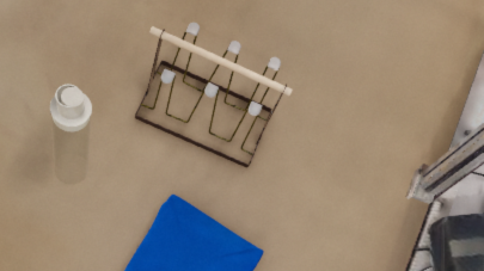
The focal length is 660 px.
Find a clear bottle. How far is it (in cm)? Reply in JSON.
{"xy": [73, 155], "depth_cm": 104.2}
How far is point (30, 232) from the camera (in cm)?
111.8
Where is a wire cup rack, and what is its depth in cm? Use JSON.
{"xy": [193, 30], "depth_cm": 109.9}
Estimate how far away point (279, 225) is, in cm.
119.2
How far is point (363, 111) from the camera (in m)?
1.293
